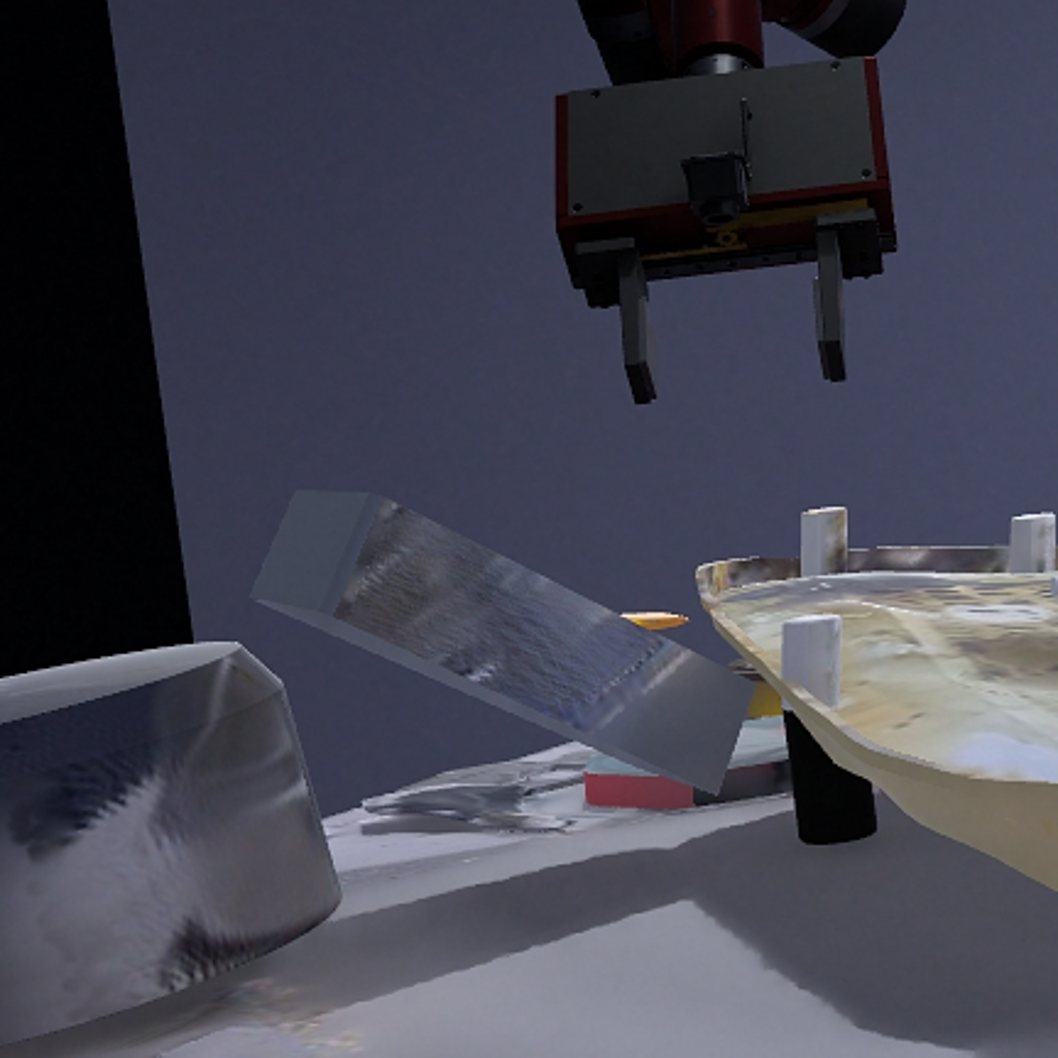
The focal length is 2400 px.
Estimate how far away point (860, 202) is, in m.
1.06
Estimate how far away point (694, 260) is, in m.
1.08
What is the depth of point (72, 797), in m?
0.56
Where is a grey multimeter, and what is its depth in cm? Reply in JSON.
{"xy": [571, 667], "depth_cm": 66.7}
